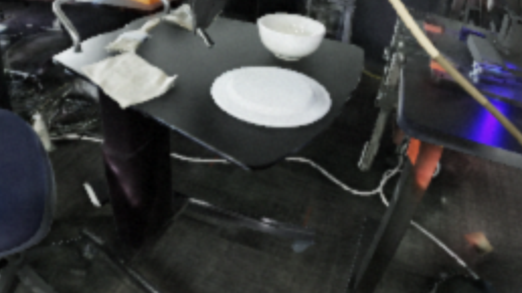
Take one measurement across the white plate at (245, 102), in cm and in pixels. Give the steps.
Real size ≈ 19.1 cm
Edge pixels: (212, 96), (329, 96)
Size in pixels = 329 - 212 = 117 px
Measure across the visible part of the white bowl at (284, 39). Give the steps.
Real size ≈ 11.4 cm
Edge pixels: (261, 37), (323, 37)
Size in pixels = 323 - 261 = 62 px
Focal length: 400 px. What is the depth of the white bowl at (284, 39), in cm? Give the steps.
Depth = focal length × real size / size in pixels = 400 × 11.4 / 62 = 73.5 cm
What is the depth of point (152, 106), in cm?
58.7
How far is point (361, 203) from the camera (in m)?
1.397
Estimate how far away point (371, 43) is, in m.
2.220
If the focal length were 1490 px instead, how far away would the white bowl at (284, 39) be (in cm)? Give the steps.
Depth = focal length × real size / size in pixels = 1490 × 11.4 / 62 = 274.0 cm
